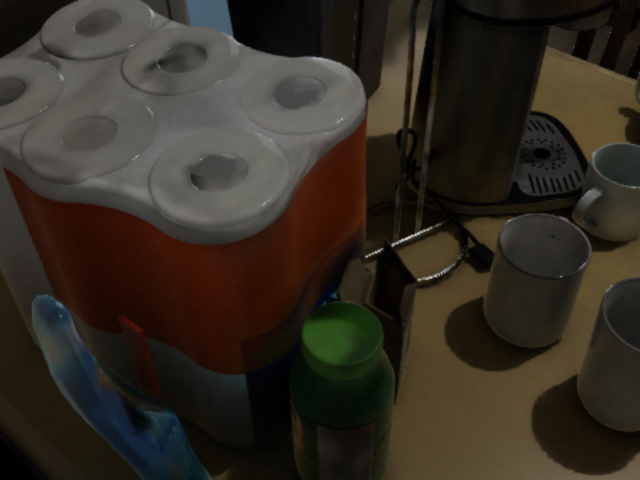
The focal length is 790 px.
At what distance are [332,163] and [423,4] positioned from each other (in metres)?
0.76

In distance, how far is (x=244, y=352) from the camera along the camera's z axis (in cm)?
61.7

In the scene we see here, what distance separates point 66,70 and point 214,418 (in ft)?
1.07

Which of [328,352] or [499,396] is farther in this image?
[499,396]

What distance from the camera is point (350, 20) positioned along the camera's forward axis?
0.92 metres

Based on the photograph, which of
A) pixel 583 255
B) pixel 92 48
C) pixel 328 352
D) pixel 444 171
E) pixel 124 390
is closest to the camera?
pixel 328 352

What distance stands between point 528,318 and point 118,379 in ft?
1.28

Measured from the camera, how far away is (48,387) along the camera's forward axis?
2.560 ft

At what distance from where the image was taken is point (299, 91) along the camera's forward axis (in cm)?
61.8

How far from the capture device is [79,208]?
56.2cm

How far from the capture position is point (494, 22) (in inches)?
29.62

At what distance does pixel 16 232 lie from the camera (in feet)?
2.15

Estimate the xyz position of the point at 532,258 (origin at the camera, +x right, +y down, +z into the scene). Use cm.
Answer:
(21.9, 1.9, 82.4)

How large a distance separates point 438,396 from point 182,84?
383mm

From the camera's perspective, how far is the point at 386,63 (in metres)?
1.16

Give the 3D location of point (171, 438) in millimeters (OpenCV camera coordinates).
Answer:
(-114, 152, 601)

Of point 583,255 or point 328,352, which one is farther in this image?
point 583,255

